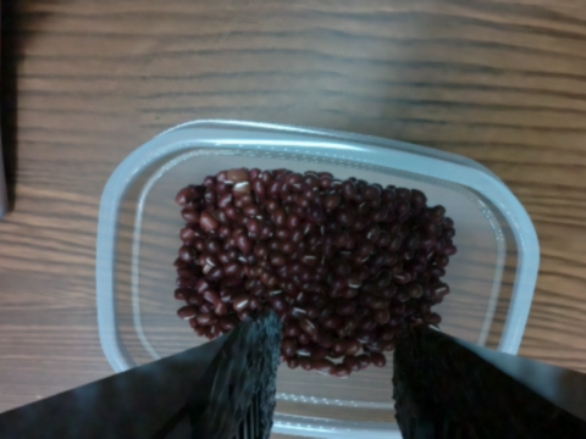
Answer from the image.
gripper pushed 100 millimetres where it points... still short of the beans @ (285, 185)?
no

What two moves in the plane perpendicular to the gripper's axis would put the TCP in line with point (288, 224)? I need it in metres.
0.020 metres left, 0.023 metres up

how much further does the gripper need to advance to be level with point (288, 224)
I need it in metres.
roughly 0.056 metres

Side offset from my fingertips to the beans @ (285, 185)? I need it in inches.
0.8 inches left

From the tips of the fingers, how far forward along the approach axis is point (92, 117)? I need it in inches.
roughly 3.9 inches

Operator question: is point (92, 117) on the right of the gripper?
no

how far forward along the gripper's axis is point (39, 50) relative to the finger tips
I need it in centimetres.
roughly 9.9 centimetres

